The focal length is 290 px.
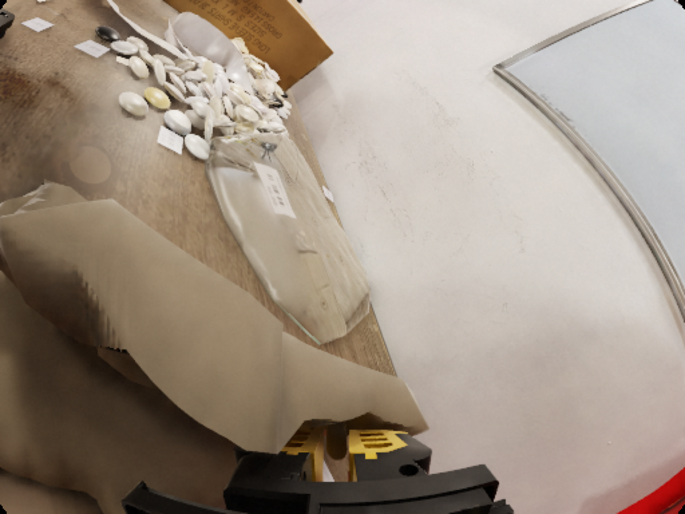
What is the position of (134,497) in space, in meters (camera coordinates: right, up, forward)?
(-0.050, -0.058, 0.040)

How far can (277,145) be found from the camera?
1.466ft

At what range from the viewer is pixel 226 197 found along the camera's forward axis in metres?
0.309

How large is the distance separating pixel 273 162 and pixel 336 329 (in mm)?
257

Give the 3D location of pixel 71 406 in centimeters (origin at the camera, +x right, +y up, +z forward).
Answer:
(-13.2, -7.2, 8.4)

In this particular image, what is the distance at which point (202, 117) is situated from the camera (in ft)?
1.005

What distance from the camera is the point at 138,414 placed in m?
0.114

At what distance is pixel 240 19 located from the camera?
20.81 inches

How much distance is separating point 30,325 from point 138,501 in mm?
114

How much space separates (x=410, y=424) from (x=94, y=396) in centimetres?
16.0

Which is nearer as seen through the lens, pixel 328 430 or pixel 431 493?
pixel 431 493

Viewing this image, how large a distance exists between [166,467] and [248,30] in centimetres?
84.5

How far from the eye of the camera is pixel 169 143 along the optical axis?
271 millimetres

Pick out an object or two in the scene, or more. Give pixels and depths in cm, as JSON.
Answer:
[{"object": "yellow round disc", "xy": [158, 102], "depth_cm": 27.1}, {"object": "clear flat package", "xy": [307, 257], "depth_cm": 37.0}, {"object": "long whitish strip", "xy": [221, 51], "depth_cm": 46.4}, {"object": "white oval disc", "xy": [133, 107], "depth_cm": 22.9}]

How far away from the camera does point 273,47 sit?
2.065 feet

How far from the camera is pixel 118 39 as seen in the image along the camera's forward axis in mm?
236

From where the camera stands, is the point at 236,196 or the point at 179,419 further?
the point at 236,196
